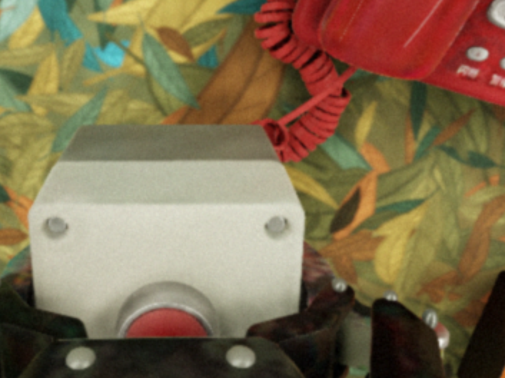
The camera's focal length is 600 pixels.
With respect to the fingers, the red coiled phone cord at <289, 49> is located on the right.
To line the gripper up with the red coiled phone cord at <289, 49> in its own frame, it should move 50 mm right and 61 mm up.
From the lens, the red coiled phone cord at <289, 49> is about 256 mm away.
